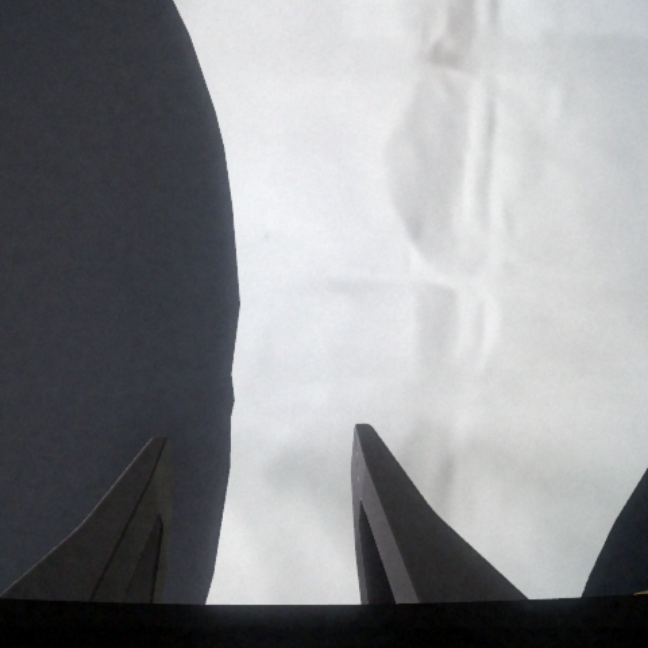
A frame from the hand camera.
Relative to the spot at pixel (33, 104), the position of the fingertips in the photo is lower.
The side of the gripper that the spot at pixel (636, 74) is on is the right.
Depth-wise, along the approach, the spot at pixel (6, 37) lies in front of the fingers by 5.4 cm.
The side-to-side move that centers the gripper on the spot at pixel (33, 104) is 4.9 cm left.
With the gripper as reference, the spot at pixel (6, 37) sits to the left.
